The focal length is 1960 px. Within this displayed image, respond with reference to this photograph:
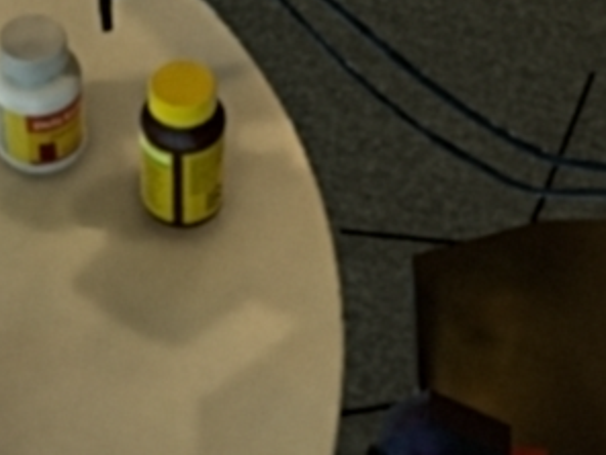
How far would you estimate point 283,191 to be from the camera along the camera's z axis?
1.211m

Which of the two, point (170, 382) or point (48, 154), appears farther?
point (48, 154)

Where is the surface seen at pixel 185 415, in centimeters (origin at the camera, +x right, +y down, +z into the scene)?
(-6.6, 10.5, 110.9)

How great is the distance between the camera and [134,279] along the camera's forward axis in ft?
3.822

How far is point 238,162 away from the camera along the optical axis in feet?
4.015

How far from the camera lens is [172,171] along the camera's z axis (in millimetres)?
1141

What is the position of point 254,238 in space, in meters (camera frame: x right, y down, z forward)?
(-0.029, 0.007, 1.188)

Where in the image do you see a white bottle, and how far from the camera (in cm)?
[54, 121], 117.5 cm

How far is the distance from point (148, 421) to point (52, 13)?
32.4 cm

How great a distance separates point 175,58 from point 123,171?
10.0 cm

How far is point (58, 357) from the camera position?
3.704ft

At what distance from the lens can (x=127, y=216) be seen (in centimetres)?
119.4

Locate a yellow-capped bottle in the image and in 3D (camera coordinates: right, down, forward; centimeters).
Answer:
(189, 164), at (-6.6, -3.6, 113.6)

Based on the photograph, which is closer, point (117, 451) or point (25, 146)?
point (117, 451)

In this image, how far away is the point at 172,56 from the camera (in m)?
1.277

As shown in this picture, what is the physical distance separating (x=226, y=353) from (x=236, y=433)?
2.13 inches

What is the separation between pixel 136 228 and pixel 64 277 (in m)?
0.055

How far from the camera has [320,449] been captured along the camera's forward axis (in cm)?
109.8
